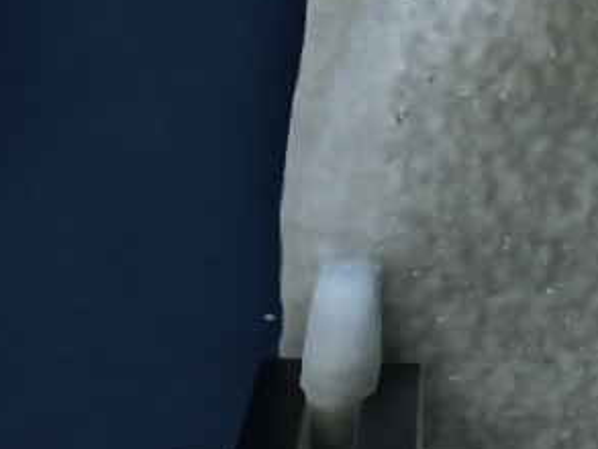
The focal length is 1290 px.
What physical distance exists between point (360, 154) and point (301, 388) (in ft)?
0.099

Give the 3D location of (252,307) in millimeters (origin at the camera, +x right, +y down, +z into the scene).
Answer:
(-7, 12, 195)

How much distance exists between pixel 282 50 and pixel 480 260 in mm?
42

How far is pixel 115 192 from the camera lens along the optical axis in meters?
0.191

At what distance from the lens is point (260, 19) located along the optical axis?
179 mm

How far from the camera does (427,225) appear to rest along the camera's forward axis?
15.9 centimetres

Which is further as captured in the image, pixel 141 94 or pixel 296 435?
pixel 141 94

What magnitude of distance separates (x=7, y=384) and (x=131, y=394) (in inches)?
0.76

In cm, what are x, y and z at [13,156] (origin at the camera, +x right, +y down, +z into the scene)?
(-4.1, -1.0, 19.0)

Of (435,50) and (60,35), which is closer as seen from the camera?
(435,50)

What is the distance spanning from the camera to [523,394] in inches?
6.66

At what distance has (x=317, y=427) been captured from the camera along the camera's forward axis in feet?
0.527

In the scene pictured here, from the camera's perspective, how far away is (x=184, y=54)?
7.15 inches

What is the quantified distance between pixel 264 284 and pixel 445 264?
4.0cm

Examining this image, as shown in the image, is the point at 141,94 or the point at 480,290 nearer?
the point at 480,290

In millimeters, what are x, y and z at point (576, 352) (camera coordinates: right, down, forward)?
(37, 17, 167)

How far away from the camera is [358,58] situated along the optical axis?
0.159m

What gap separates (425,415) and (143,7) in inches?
2.65

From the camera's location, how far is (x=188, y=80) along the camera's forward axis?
183 millimetres

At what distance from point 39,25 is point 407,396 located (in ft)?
0.240

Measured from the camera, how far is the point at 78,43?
0.599 ft
